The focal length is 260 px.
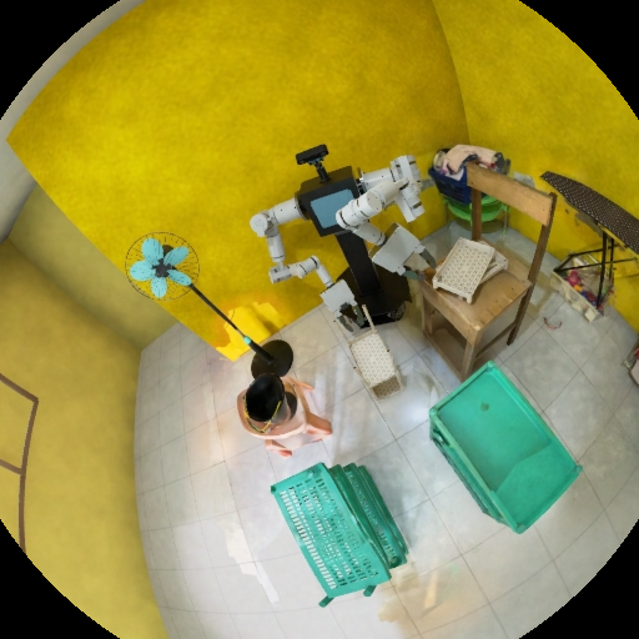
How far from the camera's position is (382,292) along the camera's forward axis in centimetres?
170.0

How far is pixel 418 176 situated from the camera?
3.494 ft

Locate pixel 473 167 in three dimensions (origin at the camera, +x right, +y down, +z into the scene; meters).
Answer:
(0.650, -0.639, 0.828)

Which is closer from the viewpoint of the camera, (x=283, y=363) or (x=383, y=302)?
(x=383, y=302)

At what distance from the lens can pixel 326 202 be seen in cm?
119.0

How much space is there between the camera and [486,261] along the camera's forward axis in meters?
1.002

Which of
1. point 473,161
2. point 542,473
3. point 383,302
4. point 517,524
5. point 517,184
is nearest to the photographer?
point 517,524

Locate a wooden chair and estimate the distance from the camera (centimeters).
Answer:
[514,278], 94.7 centimeters

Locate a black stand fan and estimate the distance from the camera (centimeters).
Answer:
(267,356), 198.7 centimeters

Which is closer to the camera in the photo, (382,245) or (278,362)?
(382,245)

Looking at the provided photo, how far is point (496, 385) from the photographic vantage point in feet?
2.607

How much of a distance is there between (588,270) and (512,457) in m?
1.595

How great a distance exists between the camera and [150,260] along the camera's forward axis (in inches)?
41.10

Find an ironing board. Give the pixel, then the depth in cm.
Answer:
(570,187), 89.8 cm

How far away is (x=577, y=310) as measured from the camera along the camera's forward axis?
118.8 centimetres

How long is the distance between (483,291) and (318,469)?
1.006m

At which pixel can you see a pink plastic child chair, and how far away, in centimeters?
(296,407), 145.9 centimeters

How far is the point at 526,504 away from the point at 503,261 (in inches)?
40.51

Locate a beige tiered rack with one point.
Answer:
[373, 353]

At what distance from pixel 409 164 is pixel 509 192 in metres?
0.494

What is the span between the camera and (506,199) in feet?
2.540

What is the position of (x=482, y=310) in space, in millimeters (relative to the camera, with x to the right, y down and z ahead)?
(686, -39, 945)

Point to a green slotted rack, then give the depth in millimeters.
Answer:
(348, 509), 728 millimeters
